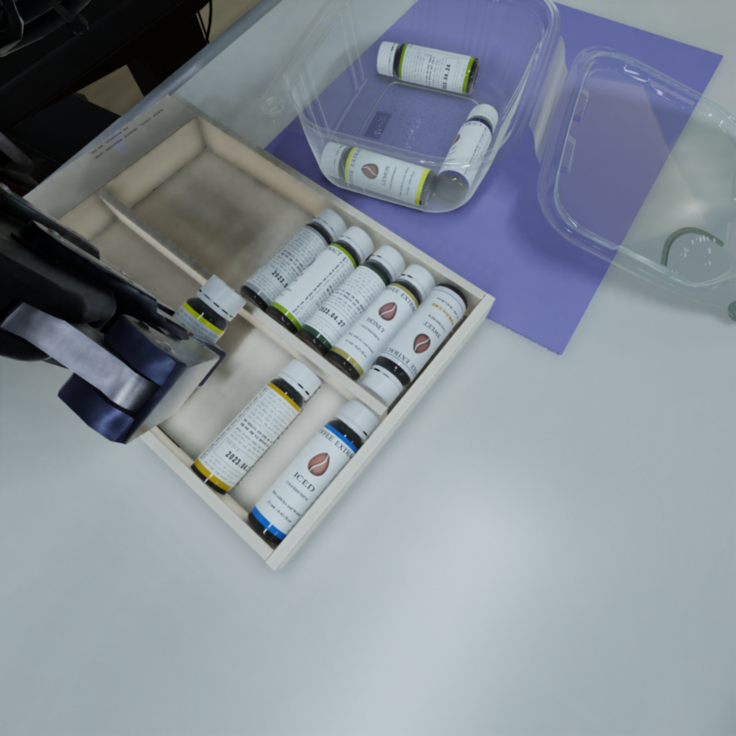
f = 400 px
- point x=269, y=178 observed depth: 28.5 cm
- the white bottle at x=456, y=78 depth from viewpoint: 30.8 cm
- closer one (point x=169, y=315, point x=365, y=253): point x=169, y=315
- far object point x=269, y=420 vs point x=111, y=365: point x=269, y=420
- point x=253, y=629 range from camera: 19.3 cm
